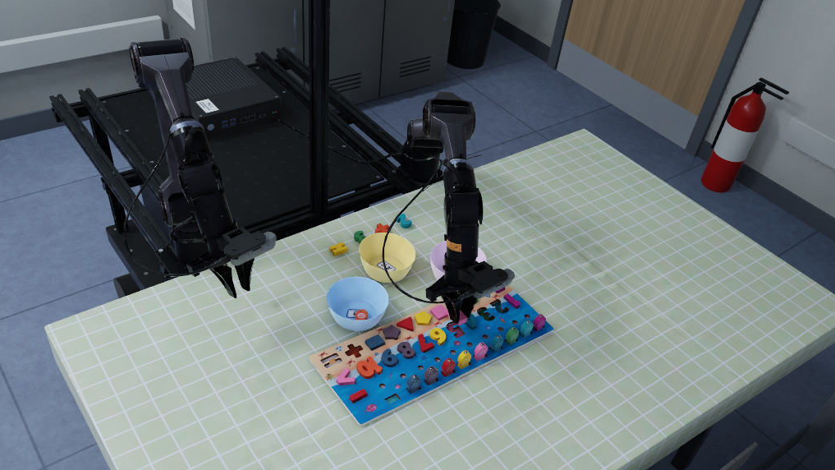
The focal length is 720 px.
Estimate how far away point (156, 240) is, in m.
1.517
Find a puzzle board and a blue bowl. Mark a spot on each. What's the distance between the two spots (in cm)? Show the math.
Puzzle board: at (499, 316), depth: about 143.1 cm
Blue bowl: at (375, 294), depth: about 141.7 cm
Offset in the image plane: about 25.1 cm
Depth offset = 143.1 - 141.7 = 1.4 cm
Distance = sqrt(offset in the image plane^2 + depth offset^2) = sqrt(25.1^2 + 1.4^2) = 25.1 cm
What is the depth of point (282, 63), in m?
2.220
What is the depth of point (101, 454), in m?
1.937
